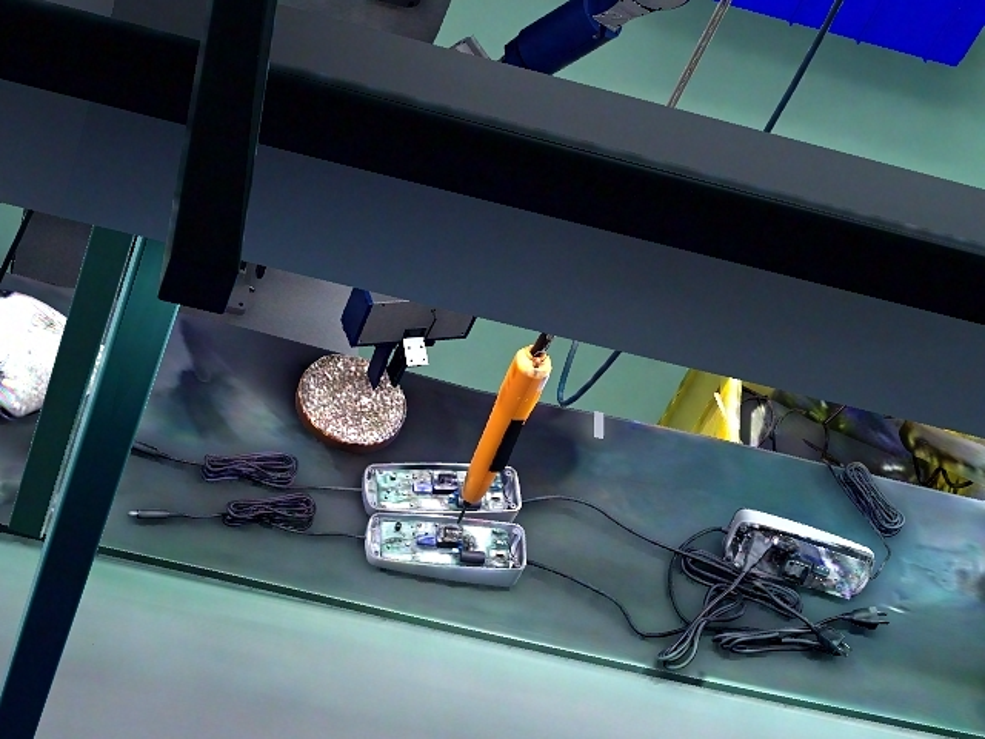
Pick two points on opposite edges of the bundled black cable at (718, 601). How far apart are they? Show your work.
True size ~ 5.0 cm
Endpoints: (706, 591), (738, 617)
Size in the image = sqrt((738 - 706)**2 + (617 - 591)**2) = 41 px
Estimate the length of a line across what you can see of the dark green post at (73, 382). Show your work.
True size ~ 4.1 cm
Endpoints: (50, 376), (88, 387)
Size in the image = sqrt((88 - 50)**2 + (387 - 376)**2) = 40 px
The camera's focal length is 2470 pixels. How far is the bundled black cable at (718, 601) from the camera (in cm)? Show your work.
Depth = focal length * true size / size in the image = 2470 * 5.0 / 41 = 301.2 cm
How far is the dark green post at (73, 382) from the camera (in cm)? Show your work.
Depth = focal length * true size / size in the image = 2470 * 4.1 / 40 = 253.2 cm
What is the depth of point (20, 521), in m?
2.80
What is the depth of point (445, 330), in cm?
298.6
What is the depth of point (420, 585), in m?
2.94
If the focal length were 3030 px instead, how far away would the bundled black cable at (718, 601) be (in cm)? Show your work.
Depth = focal length * true size / size in the image = 3030 * 5.0 / 41 = 369.5 cm
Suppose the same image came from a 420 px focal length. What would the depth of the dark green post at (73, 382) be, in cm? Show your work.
Depth = focal length * true size / size in the image = 420 * 4.1 / 40 = 43.0 cm
